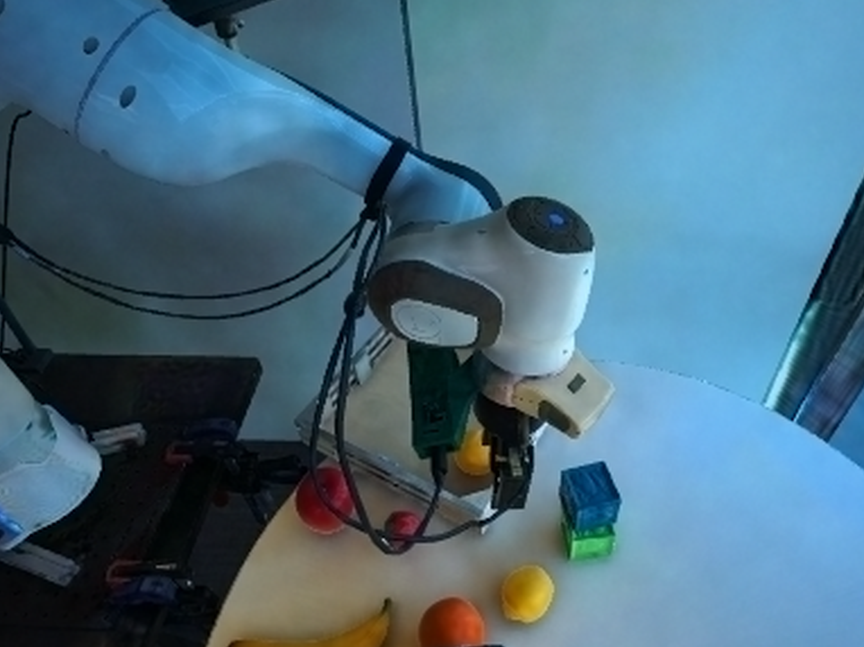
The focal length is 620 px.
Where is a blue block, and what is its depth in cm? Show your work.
Position in the image: (598, 494)
Opposite edges: (581, 466), (598, 526)
Size in pixels = √((598 - 581)² + (526 - 466)²) = 62 px
Actual size ≈ 7.5 cm
Distance = focal length × actual size / size in pixels = 620 × 7.5 / 62 = 75.0 cm
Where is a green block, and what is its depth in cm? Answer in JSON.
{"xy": [580, 548], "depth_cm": 76.2}
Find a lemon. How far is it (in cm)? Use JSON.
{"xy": [521, 602], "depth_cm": 69.8}
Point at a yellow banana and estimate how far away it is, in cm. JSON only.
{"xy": [344, 645], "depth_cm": 67.9}
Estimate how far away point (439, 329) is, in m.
0.489
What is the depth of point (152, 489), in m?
0.886
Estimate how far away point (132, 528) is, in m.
0.844
